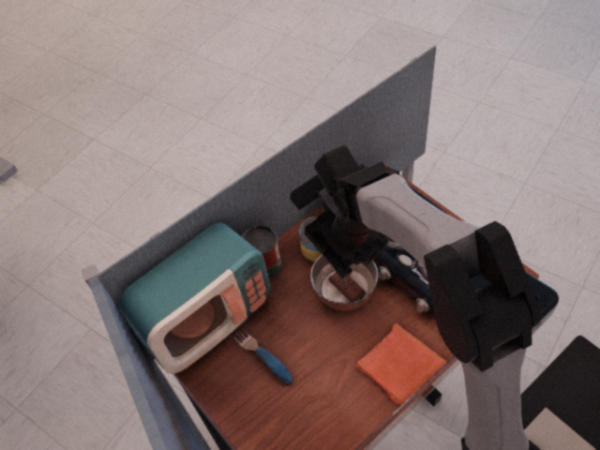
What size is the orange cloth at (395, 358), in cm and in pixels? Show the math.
Real size ≈ 9.8 cm
Edge pixels: (378, 343), (423, 384)
Apparent size = √((423 − 378)² + (384 − 343)²) = 61 px
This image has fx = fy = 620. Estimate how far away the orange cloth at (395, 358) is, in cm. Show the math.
Depth = focal length × real size ÷ apparent size = 620 × 9.8 ÷ 61 = 99.6 cm
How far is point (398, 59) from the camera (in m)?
2.61
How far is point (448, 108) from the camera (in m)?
2.41
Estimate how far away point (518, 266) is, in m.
0.64
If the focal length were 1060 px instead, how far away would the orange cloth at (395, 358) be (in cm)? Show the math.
Depth = focal length × real size ÷ apparent size = 1060 × 9.8 ÷ 61 = 170.3 cm
